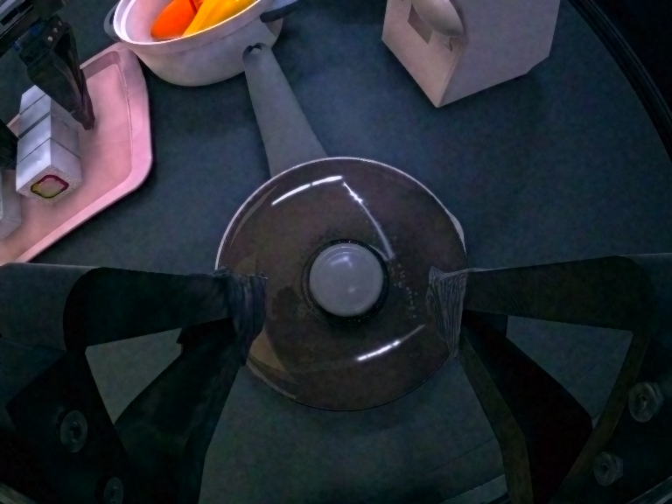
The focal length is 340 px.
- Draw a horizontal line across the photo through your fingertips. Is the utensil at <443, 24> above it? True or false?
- True.
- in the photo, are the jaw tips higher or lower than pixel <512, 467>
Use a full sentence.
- In the photo, the jaw tips appear higher than pixel <512, 467>.
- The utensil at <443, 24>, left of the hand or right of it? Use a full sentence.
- To center on the utensil at <443, 24>, the arm must translate right.
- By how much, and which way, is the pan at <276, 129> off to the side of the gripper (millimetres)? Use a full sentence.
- To line the gripper up with the pan at <276, 129>, it needs to move 33 millimetres to the left.
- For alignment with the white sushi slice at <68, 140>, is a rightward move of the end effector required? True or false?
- False
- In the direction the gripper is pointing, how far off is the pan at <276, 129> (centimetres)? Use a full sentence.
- The along-axis distance from the fingertips to the pan at <276, 129> works out to 7 centimetres.
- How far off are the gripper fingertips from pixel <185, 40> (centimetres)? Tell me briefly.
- Right now, pixel <185, 40> is 15 centimetres from the gripper tips.
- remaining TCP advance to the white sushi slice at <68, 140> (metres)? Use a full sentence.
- The remaining forward travel before the fingers are even with the white sushi slice at <68, 140> is 0.09 metres.
